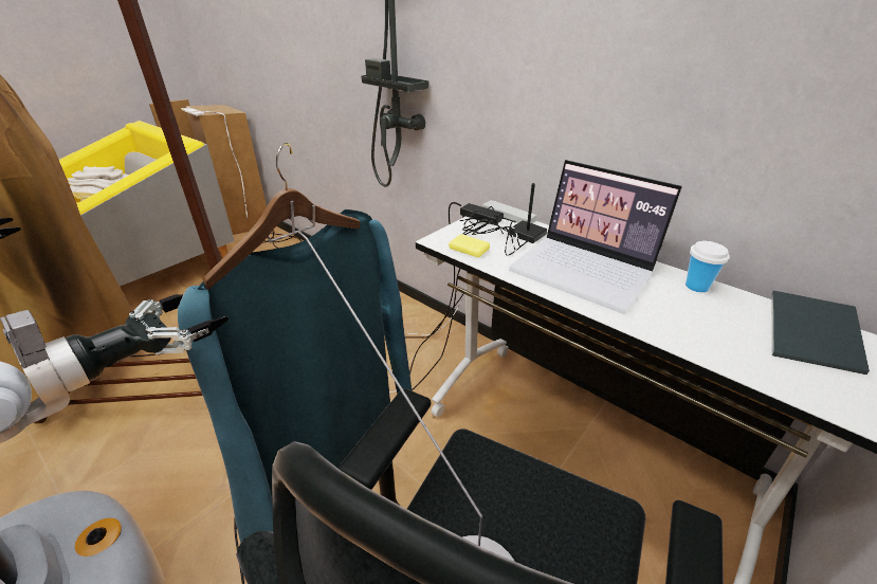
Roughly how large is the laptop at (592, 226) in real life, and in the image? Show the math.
True size ≈ 33.6 cm
Endpoints: (552, 212), (659, 252)
Size in the image = sqrt((659 - 552)^2 + (252 - 212)^2) = 114 px
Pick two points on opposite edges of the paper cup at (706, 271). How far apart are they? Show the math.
True size ≈ 13.8 cm
Endpoints: (704, 293), (711, 242)
Size in the image = sqrt((711 - 704)^2 + (293 - 242)^2) = 51 px
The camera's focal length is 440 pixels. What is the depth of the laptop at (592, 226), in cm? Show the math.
Distance = focal length * true size / size in the image = 440 * 33.6 / 114 = 129.7 cm
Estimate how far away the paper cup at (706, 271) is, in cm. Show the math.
Distance = focal length * true size / size in the image = 440 * 13.8 / 51 = 119.1 cm
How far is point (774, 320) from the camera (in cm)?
109.2
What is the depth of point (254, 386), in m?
0.882
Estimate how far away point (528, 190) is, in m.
1.703
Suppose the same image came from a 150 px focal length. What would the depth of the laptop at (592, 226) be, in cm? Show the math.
Distance = focal length * true size / size in the image = 150 * 33.6 / 114 = 44.2 cm
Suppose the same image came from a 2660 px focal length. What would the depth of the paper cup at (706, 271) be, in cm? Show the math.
Distance = focal length * true size / size in the image = 2660 * 13.8 / 51 = 719.8 cm
